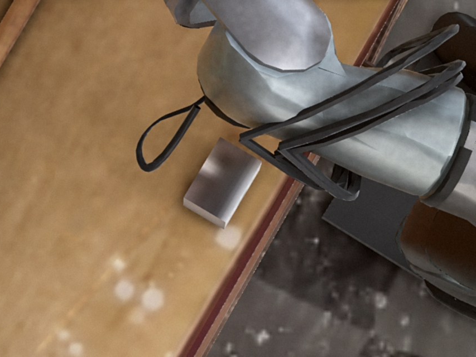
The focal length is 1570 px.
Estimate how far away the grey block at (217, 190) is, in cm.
118.8
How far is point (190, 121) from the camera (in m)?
0.904
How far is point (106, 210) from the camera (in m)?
1.160
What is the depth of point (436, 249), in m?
1.381
